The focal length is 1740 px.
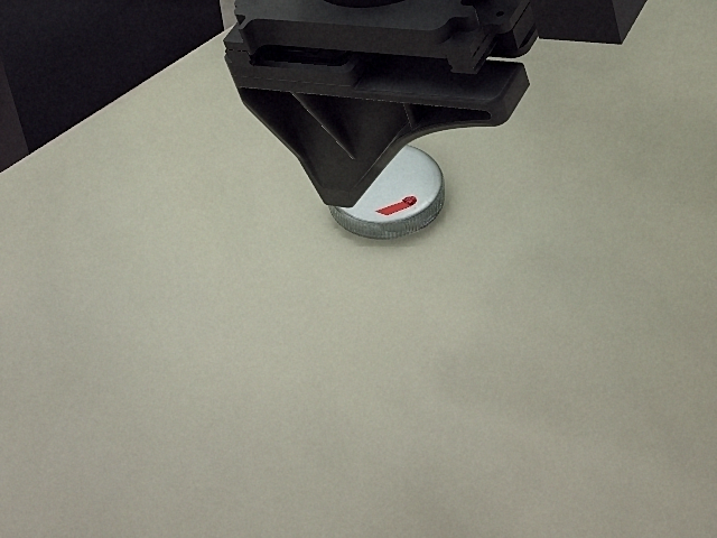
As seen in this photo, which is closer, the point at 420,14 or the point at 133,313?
the point at 420,14

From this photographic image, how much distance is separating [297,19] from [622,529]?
236 mm

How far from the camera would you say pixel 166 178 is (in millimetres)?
795

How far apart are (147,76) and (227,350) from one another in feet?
0.981

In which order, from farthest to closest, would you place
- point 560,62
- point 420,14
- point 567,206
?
point 560,62
point 567,206
point 420,14

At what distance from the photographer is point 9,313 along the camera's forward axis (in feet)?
2.446

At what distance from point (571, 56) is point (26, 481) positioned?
1.089ft

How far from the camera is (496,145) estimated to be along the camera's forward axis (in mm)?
793

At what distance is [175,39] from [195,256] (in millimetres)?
252

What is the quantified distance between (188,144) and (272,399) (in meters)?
0.160

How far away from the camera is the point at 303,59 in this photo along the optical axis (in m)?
0.560

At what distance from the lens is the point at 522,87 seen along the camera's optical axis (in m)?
0.538

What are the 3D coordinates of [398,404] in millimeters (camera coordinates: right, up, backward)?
(16, -54, -697)

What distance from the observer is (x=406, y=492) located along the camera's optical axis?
667mm

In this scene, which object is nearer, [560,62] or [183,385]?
[183,385]

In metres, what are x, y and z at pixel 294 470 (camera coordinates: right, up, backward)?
(-0.025, -0.079, -0.678)

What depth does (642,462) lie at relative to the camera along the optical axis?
66.9cm

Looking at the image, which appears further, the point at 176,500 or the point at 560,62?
the point at 560,62

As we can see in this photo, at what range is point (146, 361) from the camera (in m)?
0.722

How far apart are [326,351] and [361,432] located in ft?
0.147

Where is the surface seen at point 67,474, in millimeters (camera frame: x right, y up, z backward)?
(-115, -81, -685)

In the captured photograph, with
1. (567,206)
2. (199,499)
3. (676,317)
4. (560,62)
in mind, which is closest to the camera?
(199,499)

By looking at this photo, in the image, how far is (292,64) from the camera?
55.7 centimetres
